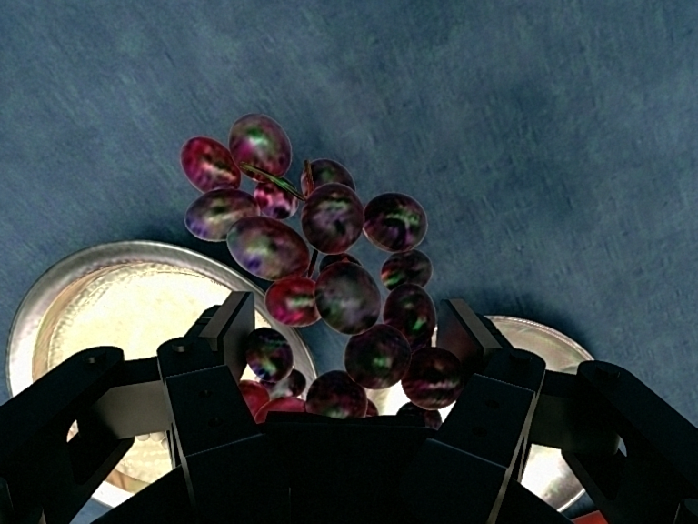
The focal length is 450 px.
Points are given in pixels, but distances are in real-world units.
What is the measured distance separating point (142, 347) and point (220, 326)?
0.110 metres

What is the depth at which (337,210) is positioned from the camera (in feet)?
0.369

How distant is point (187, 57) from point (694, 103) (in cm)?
22.0

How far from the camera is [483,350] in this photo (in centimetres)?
11.5

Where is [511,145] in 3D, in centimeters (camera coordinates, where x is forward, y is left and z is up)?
(20.0, -7.3, 5.2)

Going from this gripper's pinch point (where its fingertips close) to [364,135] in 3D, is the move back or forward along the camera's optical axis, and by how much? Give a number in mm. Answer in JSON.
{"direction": "forward", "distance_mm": 44}

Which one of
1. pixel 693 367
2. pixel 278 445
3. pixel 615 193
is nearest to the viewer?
pixel 278 445

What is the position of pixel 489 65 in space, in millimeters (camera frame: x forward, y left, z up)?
(190, -60, 84)

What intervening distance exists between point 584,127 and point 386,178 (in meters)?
0.090

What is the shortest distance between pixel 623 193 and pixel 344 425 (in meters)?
0.188

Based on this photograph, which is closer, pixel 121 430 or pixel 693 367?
pixel 121 430

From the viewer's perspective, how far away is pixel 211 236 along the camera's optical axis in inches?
4.95

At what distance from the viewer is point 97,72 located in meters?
0.191

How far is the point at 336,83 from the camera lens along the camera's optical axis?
0.630ft

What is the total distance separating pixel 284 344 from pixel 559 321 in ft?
0.502

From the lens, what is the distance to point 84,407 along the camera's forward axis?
0.091 meters

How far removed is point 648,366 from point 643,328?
0.89 inches

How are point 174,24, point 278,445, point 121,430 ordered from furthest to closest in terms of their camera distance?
point 174,24 > point 121,430 > point 278,445

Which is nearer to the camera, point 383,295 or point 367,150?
point 367,150

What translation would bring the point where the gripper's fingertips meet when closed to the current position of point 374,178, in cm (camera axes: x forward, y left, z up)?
(5.0, -1.2, 5.9)

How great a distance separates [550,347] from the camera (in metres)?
0.224

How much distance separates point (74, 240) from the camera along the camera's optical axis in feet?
0.699

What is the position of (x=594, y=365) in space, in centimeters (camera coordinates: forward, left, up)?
(10.6, -5.9, -2.5)

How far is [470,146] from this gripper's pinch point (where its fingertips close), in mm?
102

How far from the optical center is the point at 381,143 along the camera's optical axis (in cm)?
20.0

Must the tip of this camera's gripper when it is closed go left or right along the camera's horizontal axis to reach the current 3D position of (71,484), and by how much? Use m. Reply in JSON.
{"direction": "left", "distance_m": 0.054}
